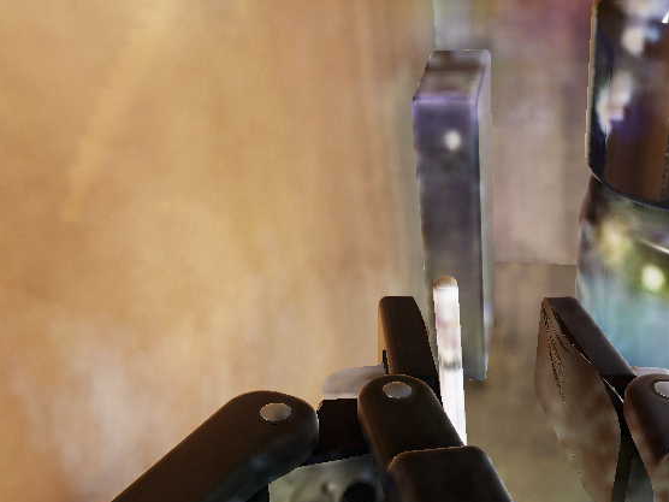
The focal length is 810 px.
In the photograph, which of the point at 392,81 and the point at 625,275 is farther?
the point at 392,81

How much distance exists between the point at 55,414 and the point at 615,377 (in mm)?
85

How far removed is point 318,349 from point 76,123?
115mm

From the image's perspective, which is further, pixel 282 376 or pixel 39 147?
pixel 282 376

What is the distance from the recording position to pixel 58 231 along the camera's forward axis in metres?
0.103

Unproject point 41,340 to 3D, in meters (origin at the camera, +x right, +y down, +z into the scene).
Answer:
(-0.036, 0.011, 0.101)

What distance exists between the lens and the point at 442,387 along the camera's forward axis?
18.7 cm

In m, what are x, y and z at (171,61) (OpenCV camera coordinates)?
(-0.026, -0.030, 0.129)

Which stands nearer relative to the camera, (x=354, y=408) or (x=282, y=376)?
(x=354, y=408)

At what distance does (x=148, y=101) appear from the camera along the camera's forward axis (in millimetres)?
122

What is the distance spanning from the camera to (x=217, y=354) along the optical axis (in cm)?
15.0

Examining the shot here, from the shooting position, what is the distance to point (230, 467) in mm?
102

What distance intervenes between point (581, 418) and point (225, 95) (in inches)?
3.33

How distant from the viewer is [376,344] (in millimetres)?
266

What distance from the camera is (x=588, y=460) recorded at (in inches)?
5.37

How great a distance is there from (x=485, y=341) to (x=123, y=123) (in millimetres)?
234

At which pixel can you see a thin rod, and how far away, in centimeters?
[449,340], 17.7 centimeters

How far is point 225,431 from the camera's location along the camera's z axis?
0.110m
